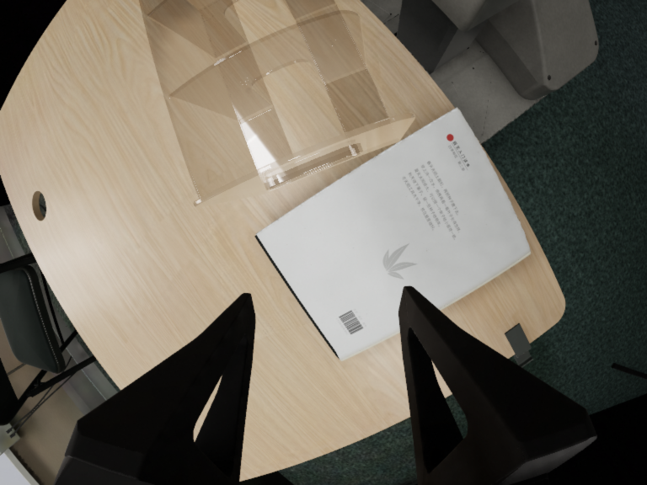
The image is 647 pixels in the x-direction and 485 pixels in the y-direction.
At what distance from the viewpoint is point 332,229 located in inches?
10.89

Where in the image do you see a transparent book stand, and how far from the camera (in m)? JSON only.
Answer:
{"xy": [234, 119], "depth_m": 0.288}

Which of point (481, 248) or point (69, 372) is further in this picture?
point (69, 372)

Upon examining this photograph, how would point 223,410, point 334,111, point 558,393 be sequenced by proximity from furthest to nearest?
point 334,111 > point 223,410 > point 558,393

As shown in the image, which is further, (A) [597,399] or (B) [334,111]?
(A) [597,399]

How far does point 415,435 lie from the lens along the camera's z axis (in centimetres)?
9.0

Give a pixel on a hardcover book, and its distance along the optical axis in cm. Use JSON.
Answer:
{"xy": [329, 250], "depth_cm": 28.0}

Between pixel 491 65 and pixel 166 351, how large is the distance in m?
0.818

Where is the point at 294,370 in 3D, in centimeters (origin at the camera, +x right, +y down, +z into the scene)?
(-3.4, 14.9, 35.6)

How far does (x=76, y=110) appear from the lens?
33.5 cm

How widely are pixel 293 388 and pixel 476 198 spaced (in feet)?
0.951

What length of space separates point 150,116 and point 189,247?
162 millimetres

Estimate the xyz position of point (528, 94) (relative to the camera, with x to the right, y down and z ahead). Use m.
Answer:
(0.442, -0.319, 0.556)

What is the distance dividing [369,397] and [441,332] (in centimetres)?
31.7

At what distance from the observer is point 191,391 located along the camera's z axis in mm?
60

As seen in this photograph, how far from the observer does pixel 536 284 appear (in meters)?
0.297

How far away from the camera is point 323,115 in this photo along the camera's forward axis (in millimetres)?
297

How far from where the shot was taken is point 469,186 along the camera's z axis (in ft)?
0.829

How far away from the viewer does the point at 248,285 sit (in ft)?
1.125
